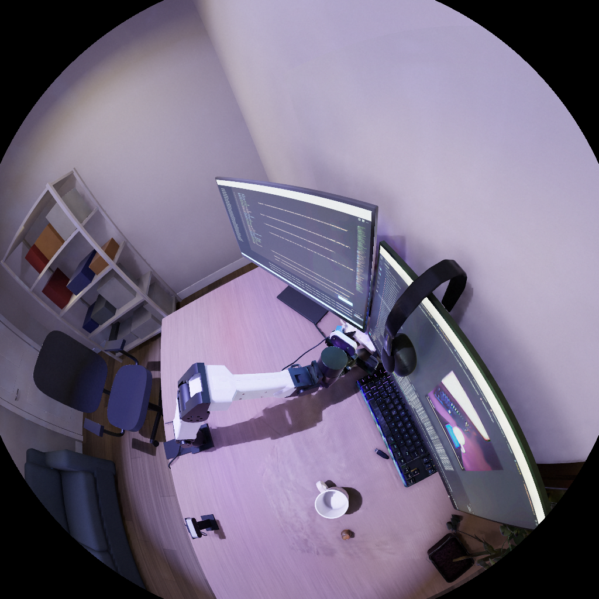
- I wonder if the headset @ (x=399, y=361) is further away from the camera than the white coffee cup @ (x=336, y=505).
= no
- Is the camera closer to the spot at (x=213, y=454) than to the computer monitor @ (x=446, y=374)?
= no
- Checking: how far is the spot at (x=240, y=433) from my camera right now in centimeters? Number only.
= 62.1
